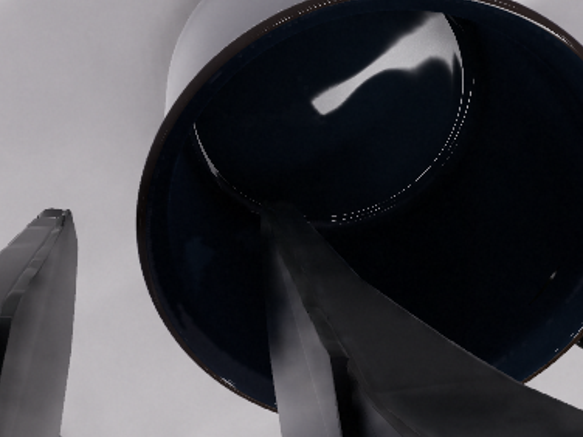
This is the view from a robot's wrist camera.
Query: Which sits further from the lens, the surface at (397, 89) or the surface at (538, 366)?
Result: Looks like the surface at (397, 89).
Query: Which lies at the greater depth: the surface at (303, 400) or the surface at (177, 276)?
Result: The surface at (177, 276) is the more distant one.
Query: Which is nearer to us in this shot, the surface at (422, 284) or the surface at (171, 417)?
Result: The surface at (422, 284), I think.
